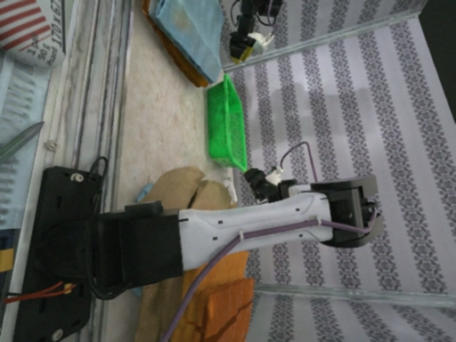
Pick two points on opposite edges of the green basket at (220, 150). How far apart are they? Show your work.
Actual size ≈ 35.1 cm
Opposite edges: (221, 81), (228, 167)
Apparent size = √((228 − 221)² + (167 − 81)²) = 86 px
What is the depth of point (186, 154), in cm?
56.2
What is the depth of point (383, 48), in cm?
91.1
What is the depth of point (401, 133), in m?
0.823
